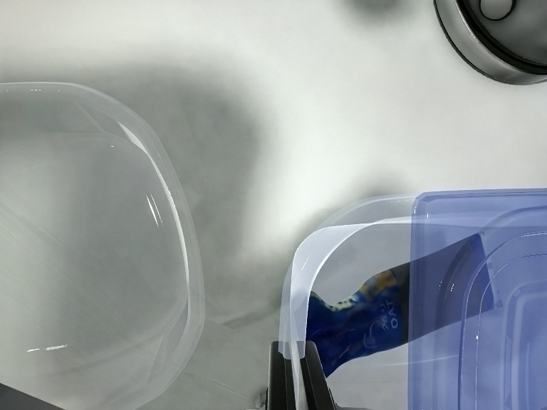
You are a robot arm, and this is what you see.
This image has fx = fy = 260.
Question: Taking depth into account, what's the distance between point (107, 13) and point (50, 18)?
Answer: The actual distance between point (107, 13) and point (50, 18) is close to 0.033 metres.

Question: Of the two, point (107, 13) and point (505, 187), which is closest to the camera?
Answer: Comparing point (107, 13) with point (505, 187), the nearer to the camera is point (107, 13).

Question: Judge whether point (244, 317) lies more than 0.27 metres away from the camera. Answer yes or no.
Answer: no

